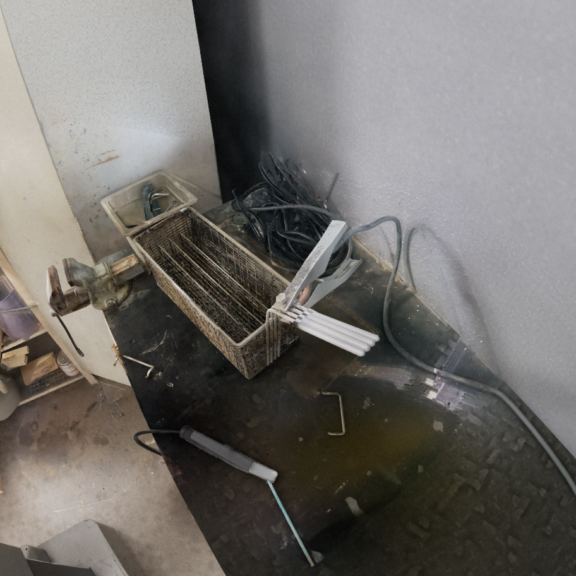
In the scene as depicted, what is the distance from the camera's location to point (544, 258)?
1.777 ft

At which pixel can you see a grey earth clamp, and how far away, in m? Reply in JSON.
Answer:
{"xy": [319, 254], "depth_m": 0.631}

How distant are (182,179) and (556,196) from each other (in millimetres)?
866

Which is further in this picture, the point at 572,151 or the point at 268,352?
the point at 268,352

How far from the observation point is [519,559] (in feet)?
1.68

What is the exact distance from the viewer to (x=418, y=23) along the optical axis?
528 millimetres

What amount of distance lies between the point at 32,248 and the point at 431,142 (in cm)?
118.5

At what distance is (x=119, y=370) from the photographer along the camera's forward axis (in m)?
1.71

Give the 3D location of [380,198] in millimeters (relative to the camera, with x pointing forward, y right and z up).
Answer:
(853, 202, 192)

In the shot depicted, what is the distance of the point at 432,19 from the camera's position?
502 mm

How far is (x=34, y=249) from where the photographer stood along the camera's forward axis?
1.13m

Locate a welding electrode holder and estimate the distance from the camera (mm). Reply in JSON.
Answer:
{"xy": [203, 440], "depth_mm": 645}

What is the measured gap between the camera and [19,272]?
127.9 cm

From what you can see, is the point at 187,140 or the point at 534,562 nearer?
the point at 534,562

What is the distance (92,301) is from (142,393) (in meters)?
0.28

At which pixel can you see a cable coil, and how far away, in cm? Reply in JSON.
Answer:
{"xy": [281, 232], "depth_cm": 94.8}

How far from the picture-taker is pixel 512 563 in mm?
511

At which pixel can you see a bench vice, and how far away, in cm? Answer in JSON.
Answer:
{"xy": [93, 282], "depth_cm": 85.7}

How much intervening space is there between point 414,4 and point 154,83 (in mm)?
584

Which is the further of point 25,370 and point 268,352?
point 25,370

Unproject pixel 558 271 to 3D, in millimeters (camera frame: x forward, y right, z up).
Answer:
(528, 411, 14)
